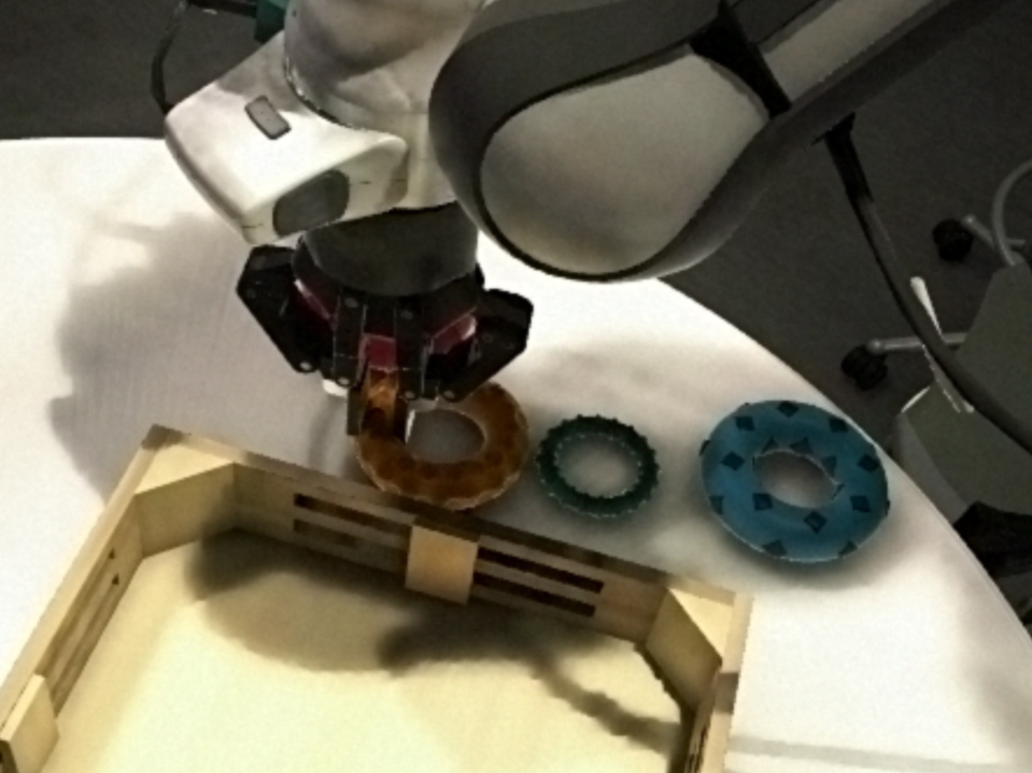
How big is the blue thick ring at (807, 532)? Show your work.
True size ≈ 9.5 cm
Edges: (728, 414), (860, 547)
Apparent size = √((860 − 728)² + (547 − 414)²) = 187 px
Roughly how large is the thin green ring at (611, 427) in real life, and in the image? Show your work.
True size ≈ 6.1 cm
Edges: (547, 437), (651, 496)
Apparent size = √((651 − 547)² + (496 − 437)²) = 120 px
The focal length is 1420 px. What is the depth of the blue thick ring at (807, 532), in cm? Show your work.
Distance = focal length × true size / apparent size = 1420 × 9.5 / 187 = 72.1 cm
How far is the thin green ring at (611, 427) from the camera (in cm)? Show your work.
Distance = focal length × true size / apparent size = 1420 × 6.1 / 120 = 72.2 cm
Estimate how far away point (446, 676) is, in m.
0.64
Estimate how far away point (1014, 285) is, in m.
1.71
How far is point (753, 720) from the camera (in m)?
0.65
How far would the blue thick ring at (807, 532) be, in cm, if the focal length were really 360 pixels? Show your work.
Distance = focal length × true size / apparent size = 360 × 9.5 / 187 = 18.3 cm
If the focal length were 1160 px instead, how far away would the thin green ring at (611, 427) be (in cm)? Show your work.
Distance = focal length × true size / apparent size = 1160 × 6.1 / 120 = 59.0 cm
